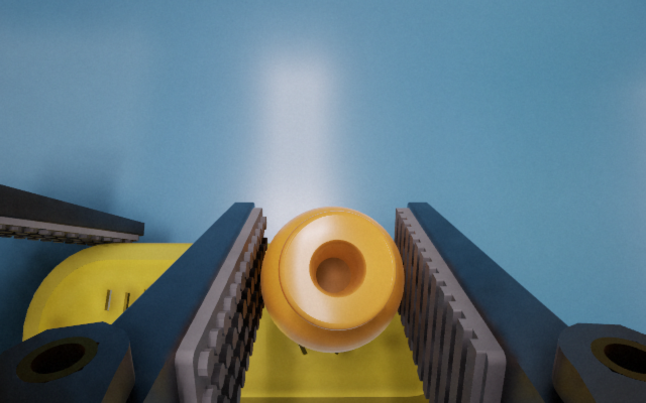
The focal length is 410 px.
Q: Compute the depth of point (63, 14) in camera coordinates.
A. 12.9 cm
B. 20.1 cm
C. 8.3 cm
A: B
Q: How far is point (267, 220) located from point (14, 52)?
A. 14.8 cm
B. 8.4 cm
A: A
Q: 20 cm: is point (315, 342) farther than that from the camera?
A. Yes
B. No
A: B
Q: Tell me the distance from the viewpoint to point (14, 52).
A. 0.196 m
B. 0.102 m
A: A
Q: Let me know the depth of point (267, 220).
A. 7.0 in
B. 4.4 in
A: A
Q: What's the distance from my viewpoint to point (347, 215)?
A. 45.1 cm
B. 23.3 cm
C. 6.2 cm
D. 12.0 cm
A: C
